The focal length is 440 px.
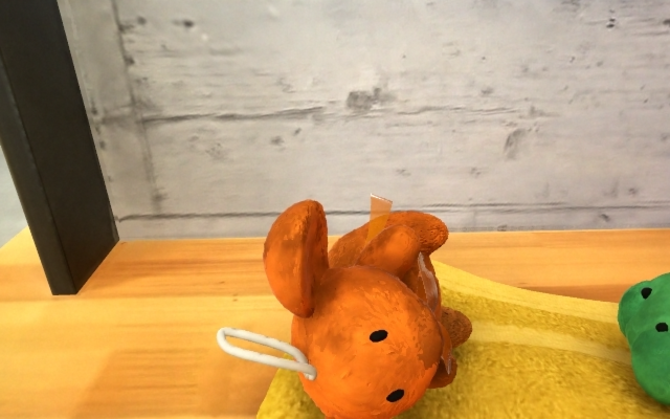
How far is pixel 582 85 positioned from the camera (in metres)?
0.207

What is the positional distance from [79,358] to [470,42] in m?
0.207

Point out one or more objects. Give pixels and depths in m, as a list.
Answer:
- orange plush toy [345,309]: 0.090 m

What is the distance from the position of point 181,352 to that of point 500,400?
0.369 feet

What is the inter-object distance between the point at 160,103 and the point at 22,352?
4.61 inches

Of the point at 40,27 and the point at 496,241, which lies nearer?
the point at 40,27

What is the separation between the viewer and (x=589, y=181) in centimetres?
23.0

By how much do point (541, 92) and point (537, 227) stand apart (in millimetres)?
75

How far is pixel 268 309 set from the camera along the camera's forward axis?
0.608ft

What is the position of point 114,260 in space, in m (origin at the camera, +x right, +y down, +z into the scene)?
(-0.111, 0.026, 0.220)

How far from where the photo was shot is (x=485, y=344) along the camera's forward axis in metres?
0.145

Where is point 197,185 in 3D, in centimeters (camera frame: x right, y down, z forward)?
(-7.1, -1.2, 22.4)

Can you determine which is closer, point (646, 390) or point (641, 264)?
point (646, 390)

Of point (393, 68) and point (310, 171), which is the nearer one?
point (393, 68)

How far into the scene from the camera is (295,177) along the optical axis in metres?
0.224

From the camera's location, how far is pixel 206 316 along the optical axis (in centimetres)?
18.2

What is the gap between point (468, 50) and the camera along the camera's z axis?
199 mm

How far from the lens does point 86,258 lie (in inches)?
7.99
